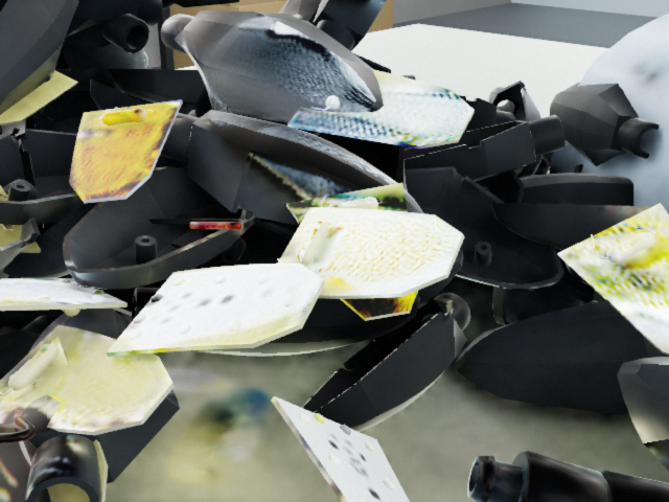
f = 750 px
depth from camera for the pointed dark housing at (295, 161)
In centimeters, please. A rough figure will do. Leave out the unit.
23

Relative to the camera, is the flat yellow-green panel at (35, 104) farther off than pixel (143, 348)? Reply YES or NO.
YES

Tell me how far into the scene pixel (498, 357) sits, measured from the camera. In centimeters, please. A rough figure will do. Leave out the unit.
25

Find the distance between pixel (35, 387) and the camera. In centimeters, please. A rough figure will do. Leave out the unit.
18

Which of pixel (81, 472) and pixel (624, 250) is the camera farther from?
pixel (624, 250)

